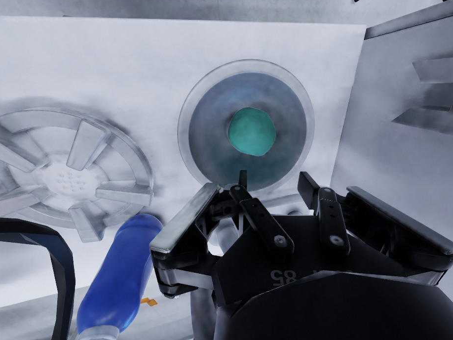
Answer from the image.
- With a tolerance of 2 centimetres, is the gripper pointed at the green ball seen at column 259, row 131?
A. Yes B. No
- B
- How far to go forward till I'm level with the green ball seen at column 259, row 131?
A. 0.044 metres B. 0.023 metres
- A
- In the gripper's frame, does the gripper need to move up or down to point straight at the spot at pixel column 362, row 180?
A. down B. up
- A
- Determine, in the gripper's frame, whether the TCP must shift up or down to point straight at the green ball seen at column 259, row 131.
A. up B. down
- A
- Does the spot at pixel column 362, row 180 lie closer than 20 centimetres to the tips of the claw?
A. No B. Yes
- B
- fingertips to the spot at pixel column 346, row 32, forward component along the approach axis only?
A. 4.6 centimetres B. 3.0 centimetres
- A
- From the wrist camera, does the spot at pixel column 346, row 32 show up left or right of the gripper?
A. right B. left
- A
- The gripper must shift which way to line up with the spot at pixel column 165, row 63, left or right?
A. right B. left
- B
